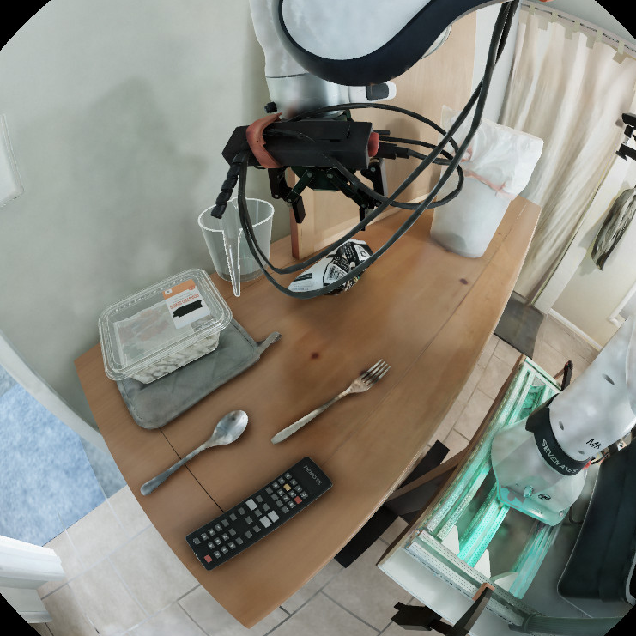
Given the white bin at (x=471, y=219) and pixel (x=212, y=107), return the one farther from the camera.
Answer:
The white bin at (x=471, y=219) is further.
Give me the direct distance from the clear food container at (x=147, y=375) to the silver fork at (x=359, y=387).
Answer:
approx 0.290 m
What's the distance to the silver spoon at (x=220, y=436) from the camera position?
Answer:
Depth: 0.321 m.
